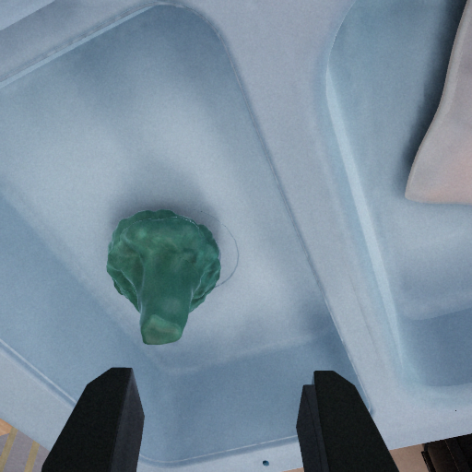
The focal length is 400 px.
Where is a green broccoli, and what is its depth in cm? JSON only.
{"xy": [182, 272], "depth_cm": 15.6}
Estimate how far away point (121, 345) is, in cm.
20.9
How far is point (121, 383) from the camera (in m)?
0.105
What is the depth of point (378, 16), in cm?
13.1
